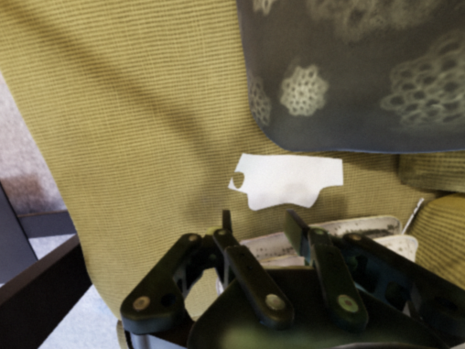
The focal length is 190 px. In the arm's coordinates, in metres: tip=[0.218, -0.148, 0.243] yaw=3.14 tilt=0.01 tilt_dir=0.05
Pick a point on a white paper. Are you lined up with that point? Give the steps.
White paper: at (282, 187)
Where the gripper would land: (241, 177)
Gap right in the picture ≈ 0.070 m
Gap up in the picture ≈ -0.017 m
Picture right, in the arm's axes = (cos(yaw), sin(yaw)) = (cos(3.14), sin(3.14)) = (-1.000, 0.002)
Picture up, in the arm's axes = (-sin(yaw), cos(yaw)) = (-0.002, -1.000)
Move = gap right · picture right + gap up · picture up = 0.070 · (-1.000, 0.002) + (-0.017) · (-0.002, -1.000) = (-0.070, 0.017) m
New position = tip + move = (0.218, -0.148) + (-0.070, 0.017) = (0.148, -0.131) m
Length of the move = √((-0.070)² + 0.017²) = 0.072 m
Lined up (within 0.02 m)? 0.072 ≥ 0.02, so no
